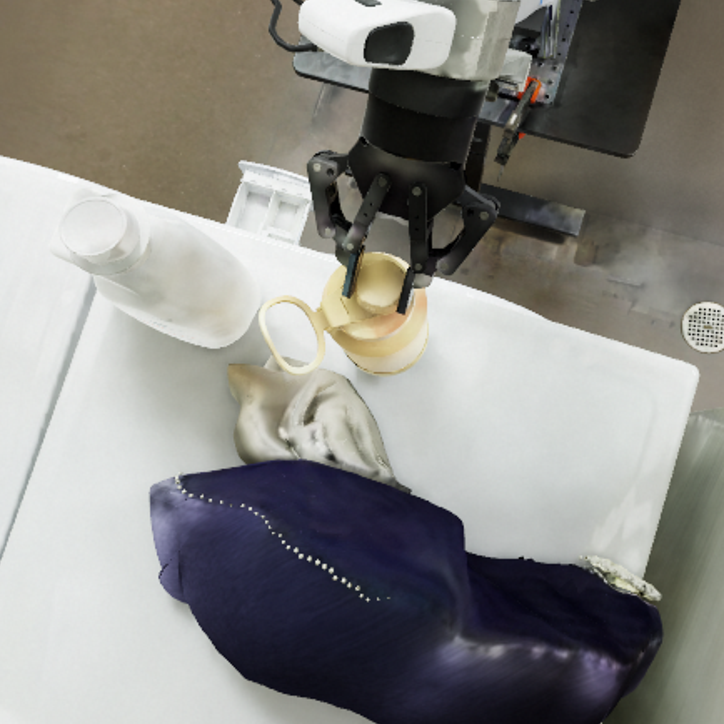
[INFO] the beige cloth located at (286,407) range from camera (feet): 3
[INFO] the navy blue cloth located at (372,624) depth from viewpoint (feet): 2
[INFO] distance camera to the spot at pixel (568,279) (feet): 7
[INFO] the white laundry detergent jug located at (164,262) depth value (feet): 2
